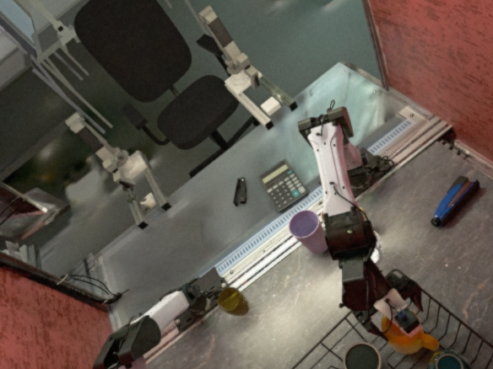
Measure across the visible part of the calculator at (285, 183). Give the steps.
Actual size ≈ 11.4 cm
Edge pixels: (268, 195), (297, 176)
Size in the image = √((297 - 268)² + (195 - 176)²) = 35 px
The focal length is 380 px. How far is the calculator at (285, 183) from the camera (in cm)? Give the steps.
Distance from the camera = focal length × actual size / size in the image = 380 × 11.4 / 35 = 123.8 cm
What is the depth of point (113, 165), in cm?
139.0
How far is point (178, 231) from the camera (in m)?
1.377
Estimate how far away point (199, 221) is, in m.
1.359
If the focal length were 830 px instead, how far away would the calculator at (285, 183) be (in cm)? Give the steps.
Distance from the camera = focal length × actual size / size in the image = 830 × 11.4 / 35 = 270.3 cm
